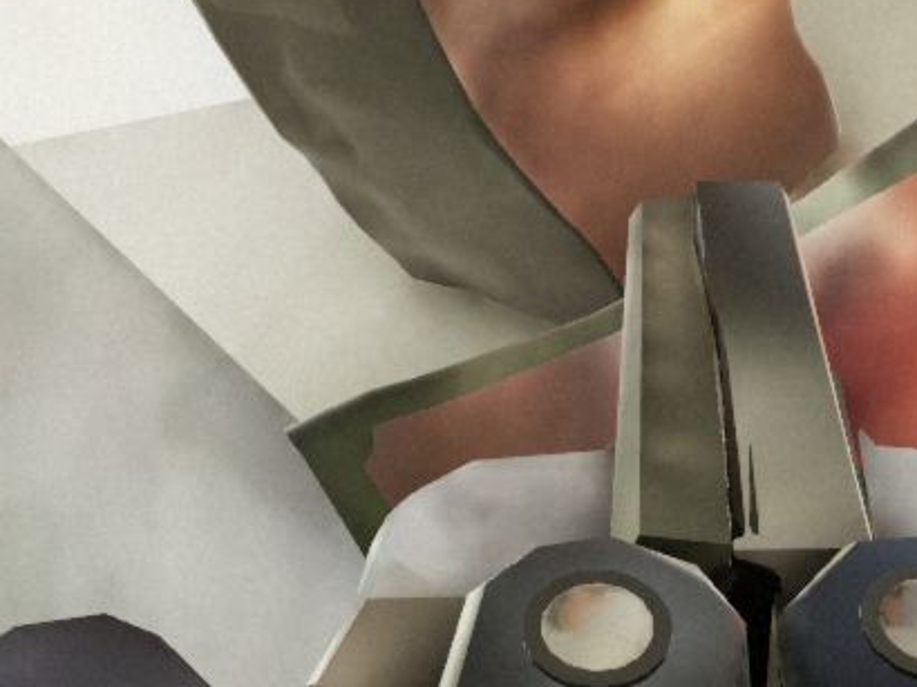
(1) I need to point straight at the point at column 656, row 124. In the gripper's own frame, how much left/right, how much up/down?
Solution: 0.001m left, 0.019m down.
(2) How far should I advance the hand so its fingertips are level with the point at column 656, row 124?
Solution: 0.076m forward.
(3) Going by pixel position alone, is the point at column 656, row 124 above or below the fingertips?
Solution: Above.
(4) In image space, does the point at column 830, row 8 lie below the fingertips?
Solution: No.
